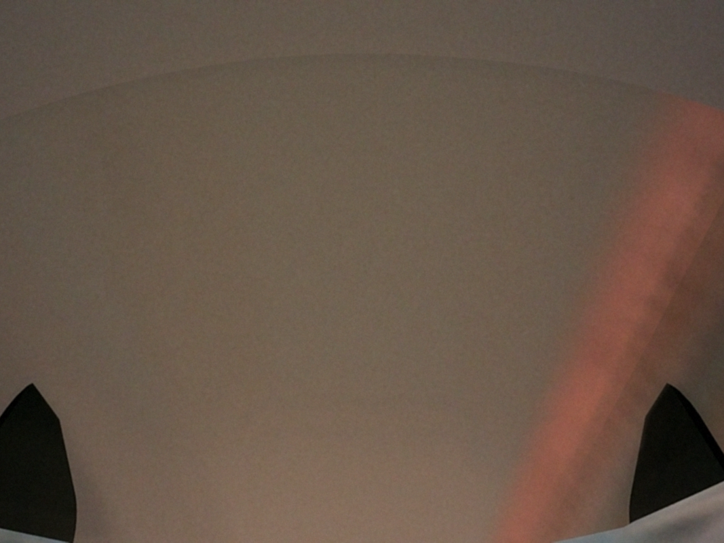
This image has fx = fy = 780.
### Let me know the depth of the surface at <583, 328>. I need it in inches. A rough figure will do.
I'd estimate 3 in.

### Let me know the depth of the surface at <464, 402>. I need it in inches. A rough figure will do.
I'd estimate 4 in.

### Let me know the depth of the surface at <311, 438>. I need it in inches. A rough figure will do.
I'd estimate 4 in.

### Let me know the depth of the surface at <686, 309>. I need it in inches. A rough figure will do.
I'd estimate 3 in.

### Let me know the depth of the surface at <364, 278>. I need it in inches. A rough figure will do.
I'd estimate 3 in.

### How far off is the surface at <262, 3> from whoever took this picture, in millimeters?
Maybe 18 mm.

